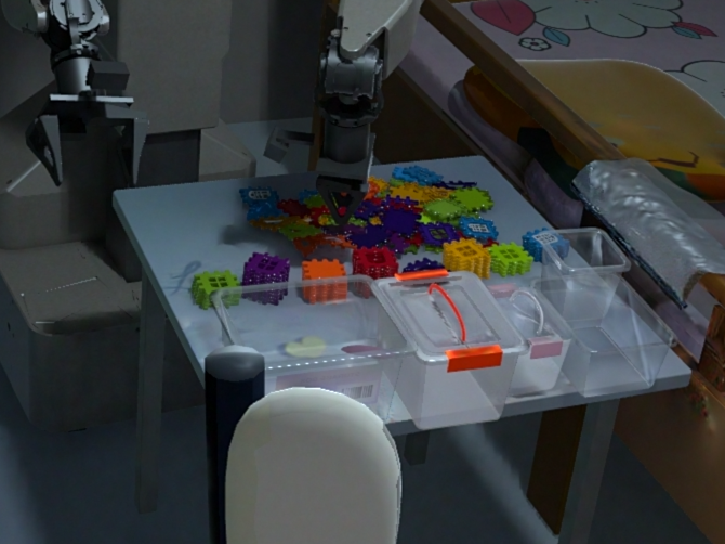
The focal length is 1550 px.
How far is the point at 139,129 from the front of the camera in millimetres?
1862

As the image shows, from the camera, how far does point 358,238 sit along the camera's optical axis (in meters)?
2.144

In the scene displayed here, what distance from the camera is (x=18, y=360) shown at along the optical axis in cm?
254.3

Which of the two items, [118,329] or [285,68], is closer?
[118,329]

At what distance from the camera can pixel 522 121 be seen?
2.474m

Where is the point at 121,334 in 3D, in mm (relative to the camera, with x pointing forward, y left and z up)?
(2479, 384, -99)

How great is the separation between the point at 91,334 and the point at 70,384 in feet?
0.310

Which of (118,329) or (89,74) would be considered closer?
(89,74)

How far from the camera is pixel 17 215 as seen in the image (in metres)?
2.605

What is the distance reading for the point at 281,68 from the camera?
12.067 feet

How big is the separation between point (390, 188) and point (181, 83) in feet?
1.342

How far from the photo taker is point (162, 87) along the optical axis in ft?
7.917

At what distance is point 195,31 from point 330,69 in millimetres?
553

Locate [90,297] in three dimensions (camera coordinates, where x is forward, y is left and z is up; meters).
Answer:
(2.533, 0.443, -0.041)

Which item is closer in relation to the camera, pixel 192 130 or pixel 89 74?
pixel 89 74

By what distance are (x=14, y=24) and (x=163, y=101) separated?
491 millimetres

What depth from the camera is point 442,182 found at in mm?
2334
